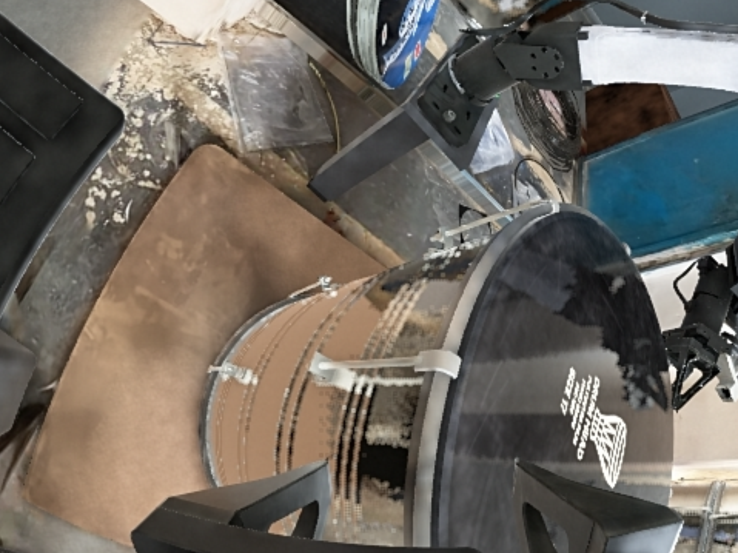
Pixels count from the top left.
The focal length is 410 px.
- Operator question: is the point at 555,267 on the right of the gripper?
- yes
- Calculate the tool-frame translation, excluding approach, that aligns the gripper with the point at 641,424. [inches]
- right: 8 in and down: 4 in
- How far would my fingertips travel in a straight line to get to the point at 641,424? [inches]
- 12 in
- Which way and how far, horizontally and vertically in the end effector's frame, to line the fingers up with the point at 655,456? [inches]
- right: 10 in and down: 6 in
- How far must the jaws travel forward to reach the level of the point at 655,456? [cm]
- 22 cm
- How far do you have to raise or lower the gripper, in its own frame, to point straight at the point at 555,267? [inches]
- up: 3 in
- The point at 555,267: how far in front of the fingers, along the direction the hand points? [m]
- 0.14 m
